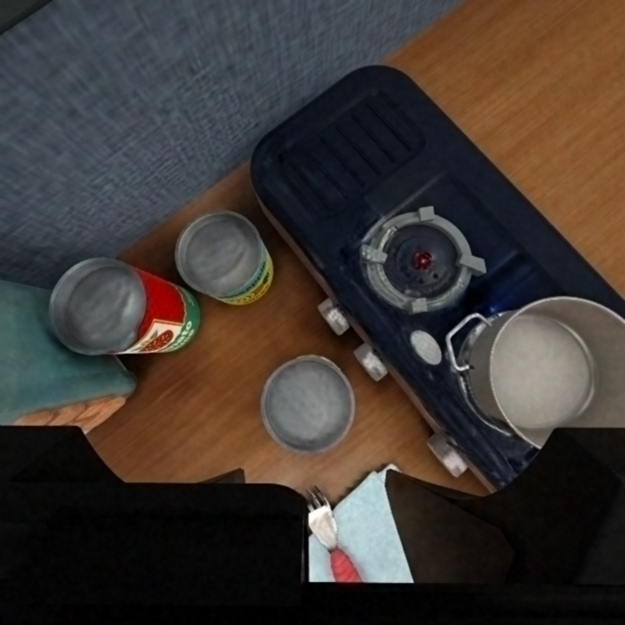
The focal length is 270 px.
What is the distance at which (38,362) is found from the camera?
0.153 metres

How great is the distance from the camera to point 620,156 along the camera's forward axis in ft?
0.837

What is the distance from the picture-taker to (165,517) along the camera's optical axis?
0.033 meters

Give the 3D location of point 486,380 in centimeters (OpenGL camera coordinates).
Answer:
(10.2, -4.0, -16.0)

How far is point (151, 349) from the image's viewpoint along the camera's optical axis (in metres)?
0.204

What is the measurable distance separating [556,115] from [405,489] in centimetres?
35.9

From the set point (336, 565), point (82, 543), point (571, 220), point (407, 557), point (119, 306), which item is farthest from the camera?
point (571, 220)

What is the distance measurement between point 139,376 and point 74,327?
0.257ft

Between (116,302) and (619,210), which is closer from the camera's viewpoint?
(116,302)

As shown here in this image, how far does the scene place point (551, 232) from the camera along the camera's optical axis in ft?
0.658

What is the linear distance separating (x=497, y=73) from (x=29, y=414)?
45.7cm

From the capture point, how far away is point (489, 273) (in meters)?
0.202

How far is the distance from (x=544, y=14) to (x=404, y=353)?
1.242ft

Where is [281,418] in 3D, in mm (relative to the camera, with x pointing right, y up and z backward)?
(-22, -74, -191)

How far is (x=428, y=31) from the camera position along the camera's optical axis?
27.6 cm

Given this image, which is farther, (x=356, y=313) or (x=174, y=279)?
(x=174, y=279)

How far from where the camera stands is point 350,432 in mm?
232
